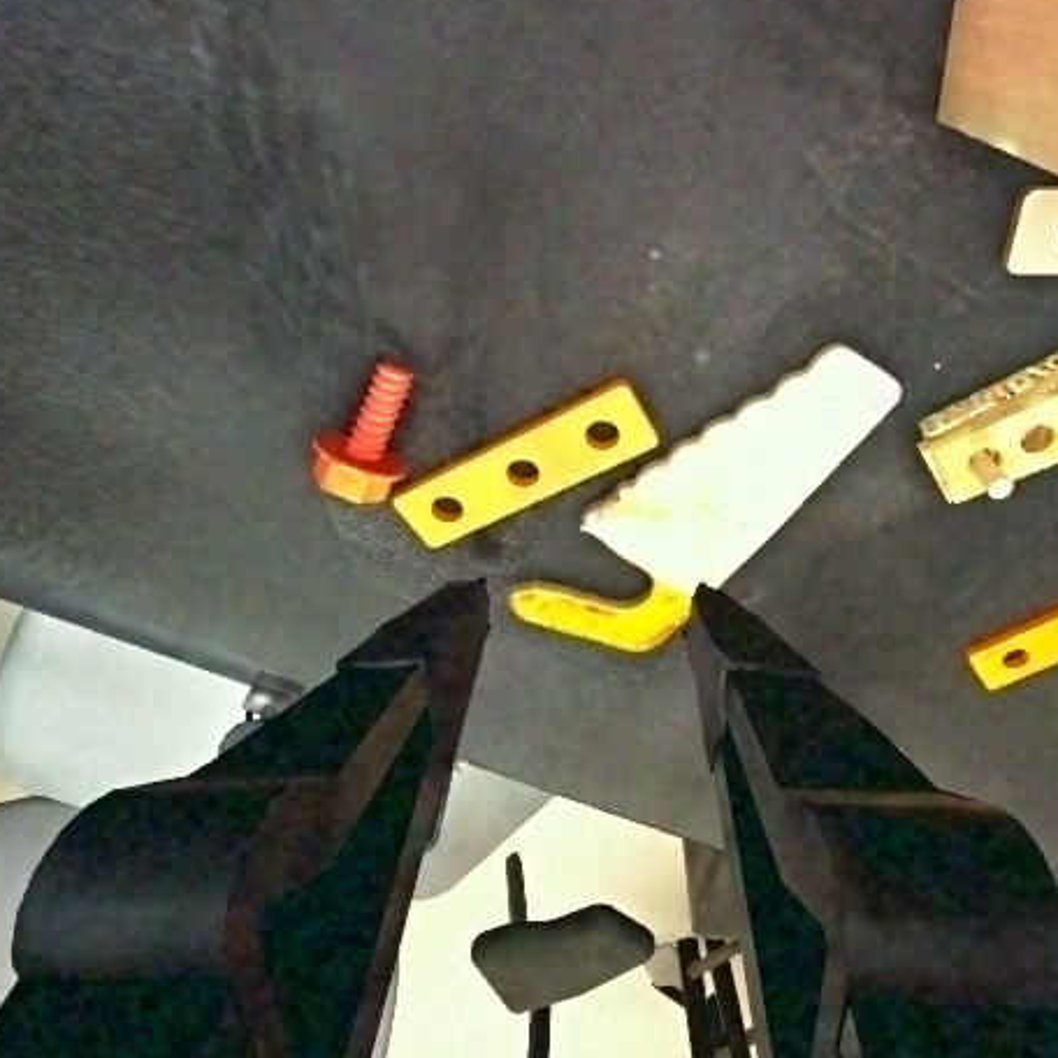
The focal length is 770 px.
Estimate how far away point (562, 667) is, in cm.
37.2
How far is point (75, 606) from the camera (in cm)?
34.4
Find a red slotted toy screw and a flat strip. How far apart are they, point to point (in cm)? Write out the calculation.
Red slotted toy screw: at (365, 476), depth ≈ 27.1 cm
Flat strip: at (502, 490), depth ≈ 30.9 cm
Gap across the image ≈ 4.3 cm
Depth gap = 30.9 − 27.1 = 3.8 cm
Total distance = √(gap across the image² + depth gap²) = √(4.3² + 3.8²) = 5.7 cm
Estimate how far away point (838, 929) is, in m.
0.068
